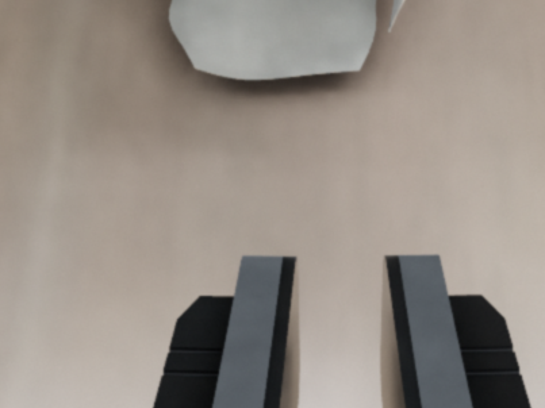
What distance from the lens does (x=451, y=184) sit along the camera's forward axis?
0.790 ft

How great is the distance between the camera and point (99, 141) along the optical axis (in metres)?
0.249

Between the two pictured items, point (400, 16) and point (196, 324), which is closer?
point (196, 324)

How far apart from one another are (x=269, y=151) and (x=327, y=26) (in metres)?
0.034

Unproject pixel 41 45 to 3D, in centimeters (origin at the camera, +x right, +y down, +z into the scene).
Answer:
(-5.7, -3.9, 26.2)

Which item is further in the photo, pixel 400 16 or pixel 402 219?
pixel 400 16

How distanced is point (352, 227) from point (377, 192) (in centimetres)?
1.1

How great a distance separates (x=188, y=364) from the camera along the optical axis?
0.380 feet

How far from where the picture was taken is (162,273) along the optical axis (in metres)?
0.234

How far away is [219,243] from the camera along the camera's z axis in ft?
0.777

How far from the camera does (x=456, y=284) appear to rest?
0.230 meters

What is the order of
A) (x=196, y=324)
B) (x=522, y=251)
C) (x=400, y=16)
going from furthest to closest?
(x=400, y=16) → (x=522, y=251) → (x=196, y=324)

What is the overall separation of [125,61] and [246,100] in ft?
0.106

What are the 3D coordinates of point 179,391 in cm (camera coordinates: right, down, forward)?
(-1.0, 2.0, 11.2)

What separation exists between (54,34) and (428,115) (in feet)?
0.311

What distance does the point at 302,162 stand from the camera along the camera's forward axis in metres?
0.245

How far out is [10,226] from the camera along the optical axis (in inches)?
9.48

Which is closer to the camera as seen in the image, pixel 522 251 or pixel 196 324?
pixel 196 324

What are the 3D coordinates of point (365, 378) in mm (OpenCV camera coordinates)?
(20, 37, 222)

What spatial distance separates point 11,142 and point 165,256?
0.048 m

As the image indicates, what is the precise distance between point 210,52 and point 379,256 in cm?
6.4

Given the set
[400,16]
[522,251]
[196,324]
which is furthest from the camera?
[400,16]

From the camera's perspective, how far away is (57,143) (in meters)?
0.249
